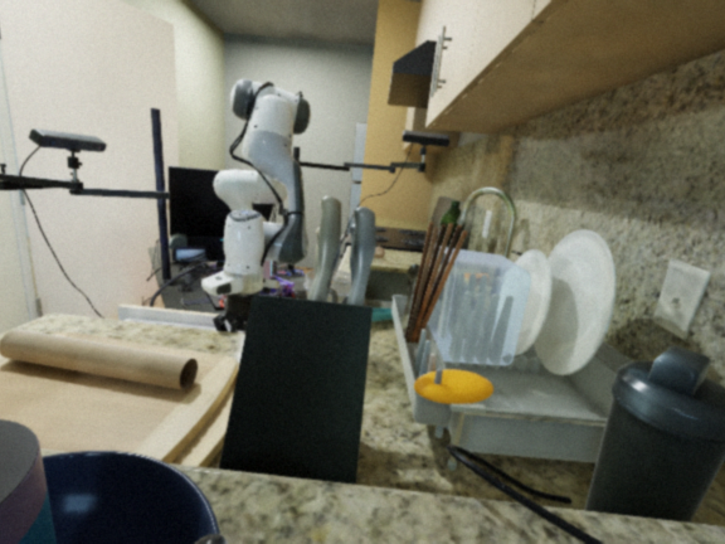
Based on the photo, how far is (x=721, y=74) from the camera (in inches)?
21.17

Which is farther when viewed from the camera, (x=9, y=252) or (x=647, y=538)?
(x=9, y=252)

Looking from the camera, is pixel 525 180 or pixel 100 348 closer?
pixel 100 348

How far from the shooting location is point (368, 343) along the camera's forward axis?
1.188 feet

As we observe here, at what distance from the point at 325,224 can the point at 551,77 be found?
66.8cm

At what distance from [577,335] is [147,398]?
0.66 meters

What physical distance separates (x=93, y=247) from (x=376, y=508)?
8.465 ft

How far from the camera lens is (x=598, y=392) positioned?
1.942ft

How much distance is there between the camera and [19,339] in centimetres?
51.9

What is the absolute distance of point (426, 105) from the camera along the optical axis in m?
2.23

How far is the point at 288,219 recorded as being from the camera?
34.46 inches

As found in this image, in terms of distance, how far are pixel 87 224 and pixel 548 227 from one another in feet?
8.09

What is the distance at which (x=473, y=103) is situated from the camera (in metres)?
1.07

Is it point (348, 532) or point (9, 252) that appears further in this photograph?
point (9, 252)

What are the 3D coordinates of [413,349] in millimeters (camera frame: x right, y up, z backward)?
(93, -142, -654)

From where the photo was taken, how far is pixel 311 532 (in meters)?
0.24

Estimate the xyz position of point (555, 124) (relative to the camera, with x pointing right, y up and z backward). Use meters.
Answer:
(0.559, 0.428, -1.035)

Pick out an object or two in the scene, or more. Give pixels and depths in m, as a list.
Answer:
- brown roll (18, 350): 0.513 m
- black bottle (647, 440): 0.308 m
- faucet spout (501, 193): 1.154 m
